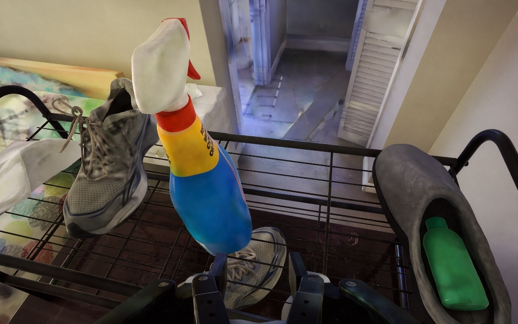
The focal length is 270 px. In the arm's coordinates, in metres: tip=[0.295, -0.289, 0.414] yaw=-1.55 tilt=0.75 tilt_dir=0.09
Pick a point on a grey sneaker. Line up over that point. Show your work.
Grey sneaker: at (111, 190)
Spot straight below the gripper: below the image
Gap right in the image: about -0.216 m
Gap up in the image: about 0.150 m
Image right, in the arm's axes = (cos(yaw), sin(yaw)) = (cos(-1.55), sin(-1.55)) = (0.021, -1.000)
Image up, in the arm's axes = (-sin(yaw), cos(yaw)) = (1.000, 0.021)
Move = gap right * image right + gap up * image up = -0.216 * (0.021, -1.000) + 0.150 * (1.000, 0.021) = (0.145, 0.219) m
Goal = tip + move = (0.295, -0.289) + (0.145, 0.219) = (0.440, -0.070) m
Distance to move = sqrt(0.145^2 + 0.219^2) = 0.263 m
Lined up before the move (within 0.02 m)? 0.263 >= 0.02, so no
